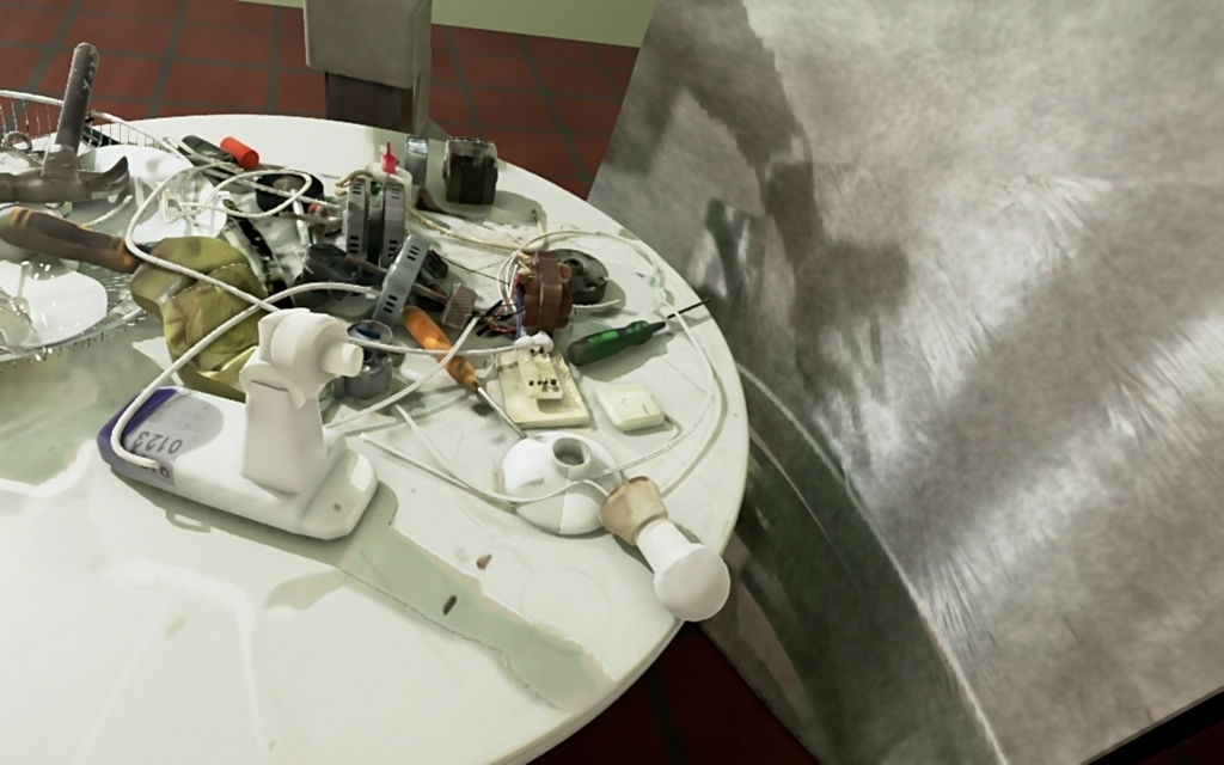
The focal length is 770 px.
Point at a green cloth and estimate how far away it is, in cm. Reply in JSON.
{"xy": [177, 295], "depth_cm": 67.3}
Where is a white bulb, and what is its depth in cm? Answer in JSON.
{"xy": [693, 598], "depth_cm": 59.0}
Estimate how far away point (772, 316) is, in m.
1.088
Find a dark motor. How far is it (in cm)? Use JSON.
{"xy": [472, 155], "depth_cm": 97.1}
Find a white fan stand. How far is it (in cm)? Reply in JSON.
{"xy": [281, 383], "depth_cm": 53.2}
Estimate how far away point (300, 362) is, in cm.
49.0
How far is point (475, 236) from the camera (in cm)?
96.9
